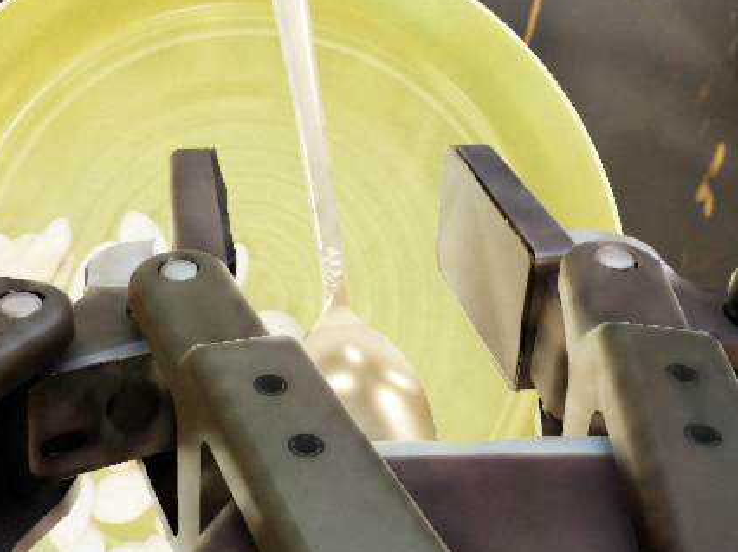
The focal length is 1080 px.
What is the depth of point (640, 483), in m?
0.089
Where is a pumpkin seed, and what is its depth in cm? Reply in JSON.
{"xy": [130, 490], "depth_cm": 27.3}
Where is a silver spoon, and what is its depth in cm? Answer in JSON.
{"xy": [340, 359], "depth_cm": 27.2}
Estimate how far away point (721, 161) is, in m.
0.276
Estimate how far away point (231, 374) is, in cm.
9.8
